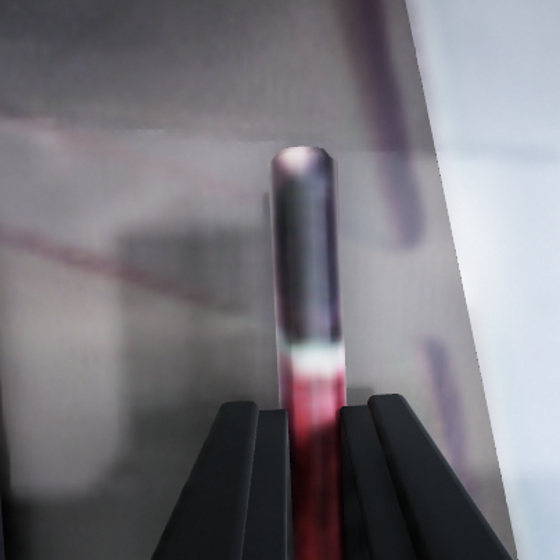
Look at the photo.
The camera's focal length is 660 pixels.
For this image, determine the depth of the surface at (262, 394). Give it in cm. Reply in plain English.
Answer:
The image puts the surface at (262, 394) at a depth of 8.8 cm.
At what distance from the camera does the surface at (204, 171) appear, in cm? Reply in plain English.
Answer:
The camera sees the surface at (204, 171) at a depth of 8.9 cm.
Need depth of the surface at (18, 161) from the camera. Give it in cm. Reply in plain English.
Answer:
The surface at (18, 161) has a depth from the camera of 9.0 cm.
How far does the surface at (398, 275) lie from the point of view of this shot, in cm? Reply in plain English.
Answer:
The depth of the surface at (398, 275) is 8.8 cm.
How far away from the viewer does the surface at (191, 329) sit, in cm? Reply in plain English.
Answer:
Measured from the camera, the surface at (191, 329) is 8.8 cm away.
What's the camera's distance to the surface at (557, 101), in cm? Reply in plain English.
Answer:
The image puts the surface at (557, 101) at a depth of 8.6 cm.
